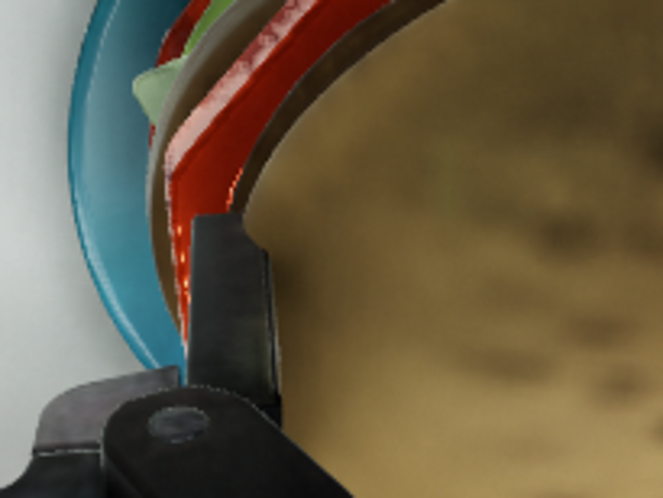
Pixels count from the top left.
Out of the spot at x=266, y=24 and the spot at x=454, y=415, which one is the farther away?
A: the spot at x=266, y=24 B: the spot at x=454, y=415
Answer:
A
What's the camera depth reading for the spot at x=447, y=253?
A: 32 centimetres B: 15 centimetres C: 7 centimetres D: 68 centimetres
Answer:
B
How far back from the lens is the spot at x=150, y=344?
A: 36 centimetres B: 23 centimetres
Answer:
B
At what distance from the camera does the spot at x=583, y=17 appear?
A: 7 centimetres B: 15 centimetres
Answer:
B
If you stretched a string from the spot at x=150, y=344 straight to the spot at x=454, y=415, how long would it be?
A: 17 centimetres B: 9 centimetres
Answer:
B
From this vantage point, how far off is the spot at x=195, y=457?
A: 7 centimetres B: 12 centimetres C: 20 centimetres
Answer:
B
Compute the depth of the spot at x=570, y=14 in camera coordinates.
A: 8 centimetres B: 26 centimetres C: 15 centimetres D: 5 centimetres
Answer:
C
